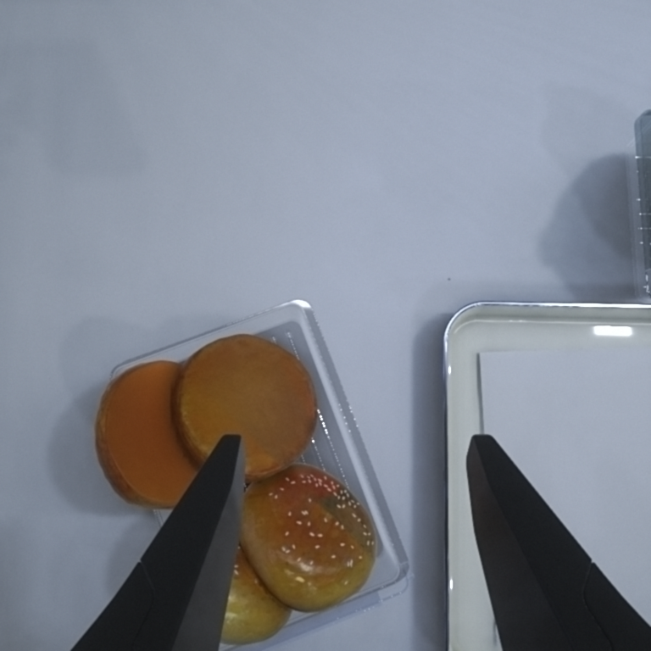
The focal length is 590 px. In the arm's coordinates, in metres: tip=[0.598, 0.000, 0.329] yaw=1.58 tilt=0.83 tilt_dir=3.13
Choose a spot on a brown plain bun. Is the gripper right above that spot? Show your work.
Brown plain bun: pixel (227, 386)
Spot straight below the gripper: (327, 414)
Gap right in the image ≈ -0.066 m
Gap up in the image ≈ 0.019 m
Image right, in the arm's axes = (cos(yaw), sin(yaw)) = (cos(1.58), sin(1.58)) = (-0.009, 1.000)
Image up, in the arm's axes = (-sin(yaw), cos(yaw)) = (-1.000, -0.009)
Move = gap right × image right + gap up × image up = -0.066 × (-0.009, 1.000) + 0.019 × (-1.000, -0.009) = (-0.018, -0.066) m
New position = tip + move = (0.598, 0.000) + (-0.018, -0.066) = (0.580, -0.066) m
Distance to move = √((-0.018)² + (-0.066)²) = 0.068 m
Lined up (within 0.02 m)? 0.068 ≥ 0.02, so no
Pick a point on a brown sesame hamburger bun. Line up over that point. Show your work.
Brown sesame hamburger bun: pixel (334, 548)
Spot straight below the gripper: (327, 414)
Gap right in the image ≈ 0.002 m
Gap up in the image ≈ -0.077 m
Image right, in the arm's axes = (cos(yaw), sin(yaw)) = (cos(1.58), sin(1.58)) = (-0.009, 1.000)
Image up, in the arm's axes = (-sin(yaw), cos(yaw)) = (-1.000, -0.009)
Move = gap right × image right + gap up × image up = 0.002 × (-0.009, 1.000) + (-0.077) × (-1.000, -0.009) = (0.077, 0.003) m
New position = tip + move = (0.598, 0.000) + (0.077, 0.003) = (0.675, 0.003) m
Distance to move = √(0.077² + 0.003²) = 0.077 m
Already lined up (within 0.02 m)? 0.077 ≥ 0.02, so no
